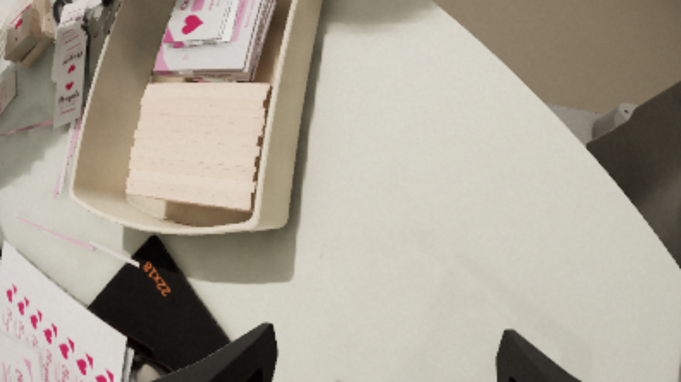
[INFO] lateral and vertical gripper move to the large thank you cards at pixel (250, 35): 0.09 meters to the left and 0.10 meters up.
[INFO] gripper advance to level with the large thank you cards at pixel (250, 35): 0.14 meters.
[INFO] the spot at (671, 315) along-axis offset from fingertips: 0.10 meters.
[INFO] the pink printed sheets at pixel (12, 357) gripper-relative location: 0.36 meters to the left, 0.14 meters down and 0.03 meters forward.
[INFO] gripper advance needed to reach the spot at (71, 301): 0.06 meters.
[INFO] the spot at (671, 315) L/R of the jaws: Right.
